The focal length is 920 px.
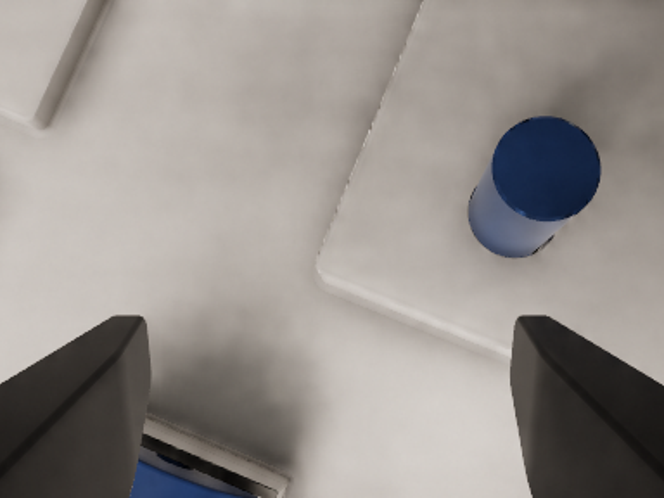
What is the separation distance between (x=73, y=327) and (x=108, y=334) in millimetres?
80

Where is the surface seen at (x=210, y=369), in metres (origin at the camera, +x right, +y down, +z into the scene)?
(-0.024, 0.024, 0.183)

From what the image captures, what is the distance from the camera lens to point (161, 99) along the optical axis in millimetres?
192

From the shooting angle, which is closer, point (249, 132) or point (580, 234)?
point (580, 234)

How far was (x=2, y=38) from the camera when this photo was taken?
7.34 inches

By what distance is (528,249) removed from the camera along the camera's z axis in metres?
0.165

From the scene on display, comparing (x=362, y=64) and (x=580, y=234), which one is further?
(x=362, y=64)

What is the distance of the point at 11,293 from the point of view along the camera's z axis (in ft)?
0.616

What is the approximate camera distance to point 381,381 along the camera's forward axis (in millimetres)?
181

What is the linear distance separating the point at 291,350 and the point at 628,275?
66mm

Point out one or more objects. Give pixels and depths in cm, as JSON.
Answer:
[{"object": "blue peg", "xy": [549, 165], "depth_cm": 13.6}]

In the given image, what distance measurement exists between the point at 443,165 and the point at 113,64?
7.4cm

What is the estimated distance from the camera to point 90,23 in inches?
7.56

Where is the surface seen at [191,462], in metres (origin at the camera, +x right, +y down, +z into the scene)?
(-0.025, 0.037, 0.161)

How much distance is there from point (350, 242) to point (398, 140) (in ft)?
0.071

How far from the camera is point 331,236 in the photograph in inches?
6.78

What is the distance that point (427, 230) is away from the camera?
0.171m
